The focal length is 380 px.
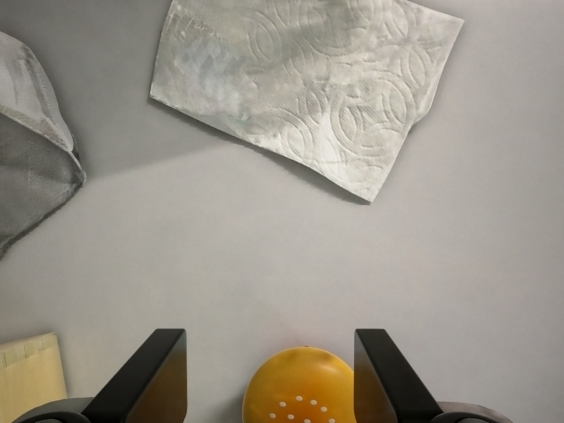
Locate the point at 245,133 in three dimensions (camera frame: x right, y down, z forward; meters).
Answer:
(-0.025, -0.054, 0.262)

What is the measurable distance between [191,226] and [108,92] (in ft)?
0.37

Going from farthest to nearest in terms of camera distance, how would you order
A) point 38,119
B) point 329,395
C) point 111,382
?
point 38,119, point 329,395, point 111,382

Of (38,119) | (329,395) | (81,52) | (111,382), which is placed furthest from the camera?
(81,52)

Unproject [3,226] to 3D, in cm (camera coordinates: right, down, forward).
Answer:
(-19.3, 1.0, 26.2)

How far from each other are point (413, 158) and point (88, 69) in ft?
0.78

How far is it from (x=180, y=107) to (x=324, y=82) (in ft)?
0.33

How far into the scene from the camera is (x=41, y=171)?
263 mm

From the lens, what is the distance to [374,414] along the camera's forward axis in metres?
0.07

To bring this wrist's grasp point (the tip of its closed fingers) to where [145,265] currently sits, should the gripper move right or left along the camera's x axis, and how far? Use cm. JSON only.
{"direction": "left", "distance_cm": 9.1}

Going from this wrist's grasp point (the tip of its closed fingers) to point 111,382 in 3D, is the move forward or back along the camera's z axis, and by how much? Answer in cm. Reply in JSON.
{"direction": "back", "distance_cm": 2.9}

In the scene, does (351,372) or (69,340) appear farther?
(69,340)

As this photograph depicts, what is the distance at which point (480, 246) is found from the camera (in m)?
0.25

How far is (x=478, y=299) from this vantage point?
0.25m

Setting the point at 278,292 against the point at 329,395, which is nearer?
the point at 329,395

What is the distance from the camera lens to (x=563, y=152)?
0.26 metres

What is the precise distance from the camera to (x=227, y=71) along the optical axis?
265 millimetres

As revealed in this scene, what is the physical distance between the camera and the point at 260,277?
25.7 cm

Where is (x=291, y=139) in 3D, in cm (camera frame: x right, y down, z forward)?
(0.7, -4.9, 26.0)

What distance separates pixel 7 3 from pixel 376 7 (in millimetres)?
267

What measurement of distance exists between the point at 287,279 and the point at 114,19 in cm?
22.5

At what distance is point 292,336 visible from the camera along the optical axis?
0.25 metres

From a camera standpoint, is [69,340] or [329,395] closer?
[329,395]

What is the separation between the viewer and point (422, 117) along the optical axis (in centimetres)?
25.3

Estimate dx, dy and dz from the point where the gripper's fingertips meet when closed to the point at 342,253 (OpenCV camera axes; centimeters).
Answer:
(4.4, -1.0, 16.4)

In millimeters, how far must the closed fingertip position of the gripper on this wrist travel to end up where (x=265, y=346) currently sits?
169

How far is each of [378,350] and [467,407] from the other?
0.062 ft
